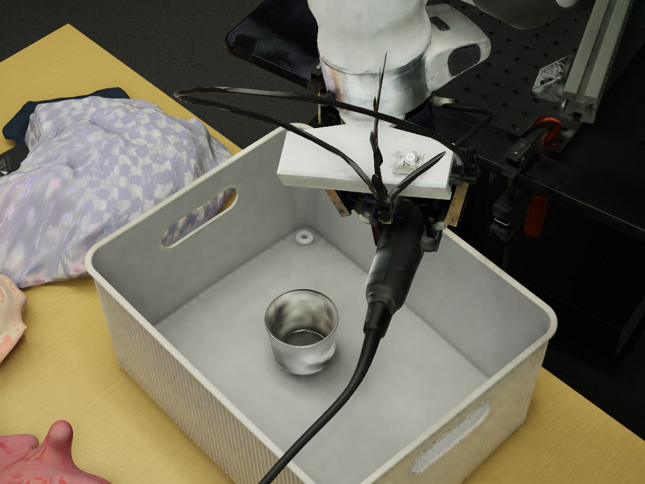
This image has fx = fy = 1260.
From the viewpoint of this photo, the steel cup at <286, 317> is 1.3 m away.
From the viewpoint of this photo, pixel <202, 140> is 1.5 m away.
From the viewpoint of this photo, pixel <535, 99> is 1.5 m away.
